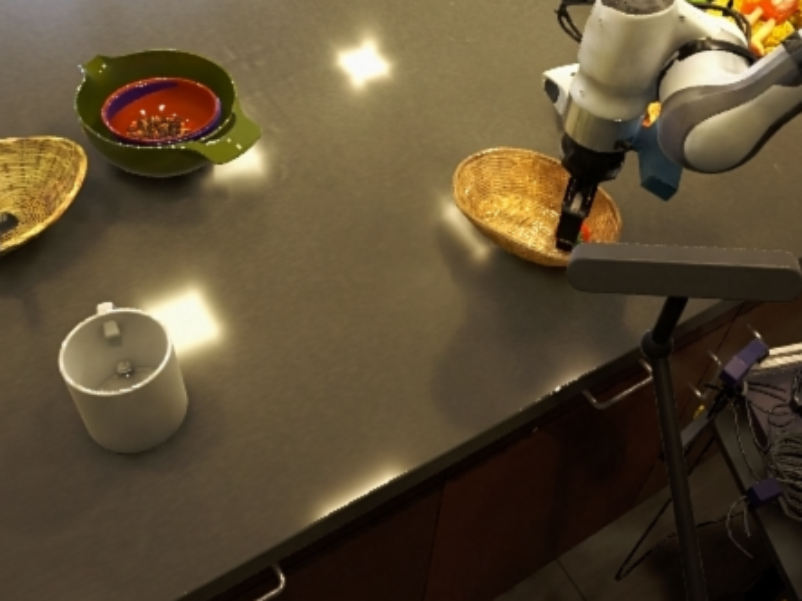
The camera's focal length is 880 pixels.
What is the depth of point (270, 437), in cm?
89.6
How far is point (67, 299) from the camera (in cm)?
96.9
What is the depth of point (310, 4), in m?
1.393
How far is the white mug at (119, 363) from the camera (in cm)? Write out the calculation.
Real size ≈ 14.6 cm
Opposite edges: (95, 310), (157, 445)
Size in the image = sqrt((157 - 95)^2 + (445 - 310)^2) = 149 px
Depth = focal length * real size / size in the image = 880 * 14.6 / 149 = 86.2 cm
